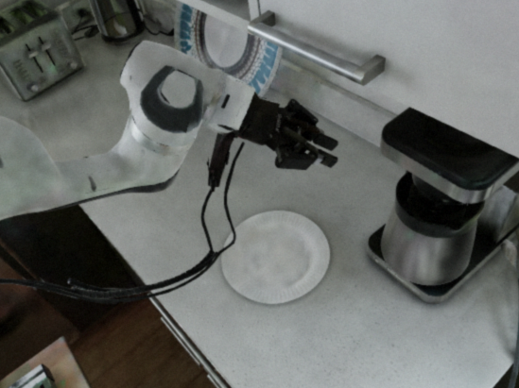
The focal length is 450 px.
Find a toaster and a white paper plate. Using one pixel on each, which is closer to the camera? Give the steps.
Toaster: pixel (20, 50), depth ≈ 139.5 cm
White paper plate: pixel (251, 264), depth ≈ 95.8 cm
Comparison: 95.8 < 139.5
Closer to the camera: white paper plate
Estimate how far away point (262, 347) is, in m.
0.84
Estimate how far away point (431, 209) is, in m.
0.71
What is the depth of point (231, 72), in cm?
121.4
